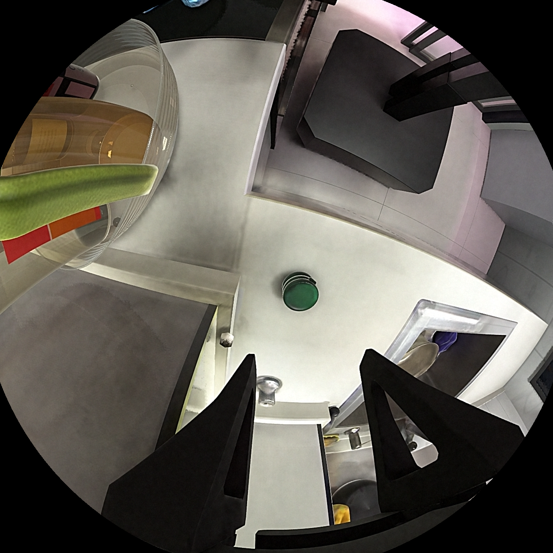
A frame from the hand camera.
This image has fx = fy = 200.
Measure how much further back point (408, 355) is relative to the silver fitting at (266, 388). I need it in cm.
28.6 cm
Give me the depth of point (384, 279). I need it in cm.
21.3 cm
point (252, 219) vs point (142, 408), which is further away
Point (252, 219)
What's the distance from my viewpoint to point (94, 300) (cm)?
12.7 cm
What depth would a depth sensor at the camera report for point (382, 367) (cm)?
6.7 cm
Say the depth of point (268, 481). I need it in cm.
19.3 cm
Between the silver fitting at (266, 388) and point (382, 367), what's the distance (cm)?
25.3 cm
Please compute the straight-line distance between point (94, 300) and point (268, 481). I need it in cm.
32.6 cm
